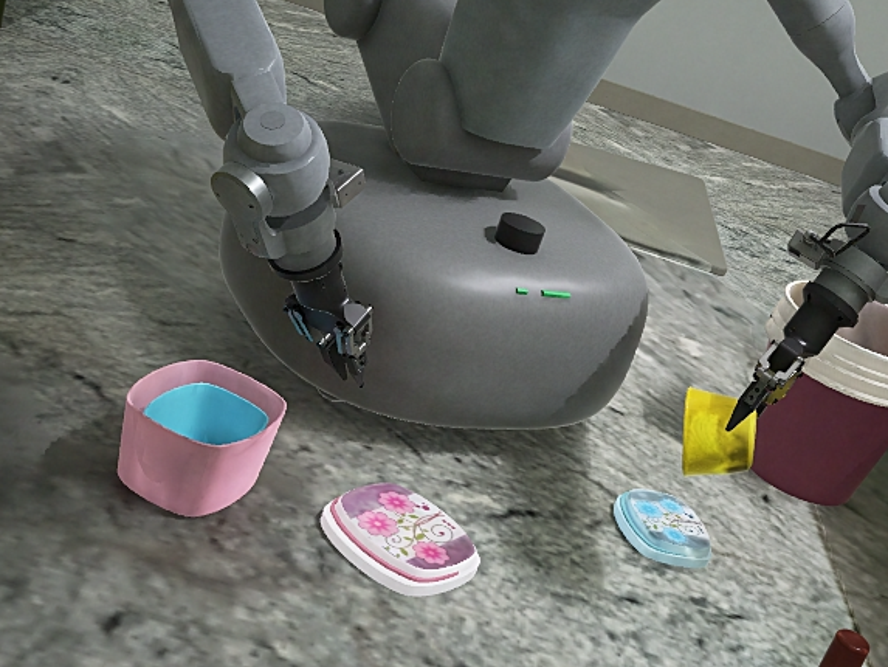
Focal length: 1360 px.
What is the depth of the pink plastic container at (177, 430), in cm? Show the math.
Real size: about 16.2 cm
Opposite edges: (125, 408), (261, 465)
Size in the image = sqrt((261 - 125)^2 + (465 - 408)^2) = 147 px
Distance from the camera = focal length * real size / size in the image = 1360 * 16.2 / 147 = 149.9 cm
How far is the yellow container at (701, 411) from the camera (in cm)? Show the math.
Real size: about 8.9 cm
Opposite edges: (717, 474), (721, 394)
Size in the image = sqrt((721 - 717)^2 + (474 - 394)^2) = 80 px
Distance from the camera = focal length * real size / size in the image = 1360 * 8.9 / 80 = 151.3 cm
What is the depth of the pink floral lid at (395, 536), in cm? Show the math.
Real size: about 17.2 cm
Opposite edges: (337, 497), (465, 583)
Size in the image = sqrt((465 - 337)^2 + (583 - 497)^2) = 154 px
Distance from the camera = focal length * real size / size in the image = 1360 * 17.2 / 154 = 151.9 cm
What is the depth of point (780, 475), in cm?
196.4
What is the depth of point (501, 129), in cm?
172.1
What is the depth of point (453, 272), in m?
1.635
